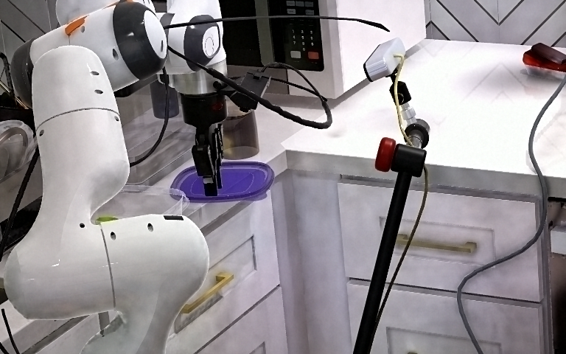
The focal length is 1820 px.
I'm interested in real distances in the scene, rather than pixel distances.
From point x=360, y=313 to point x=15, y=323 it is 0.85 m.
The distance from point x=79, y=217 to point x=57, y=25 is 1.48 m.
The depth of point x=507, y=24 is 3.71 m.
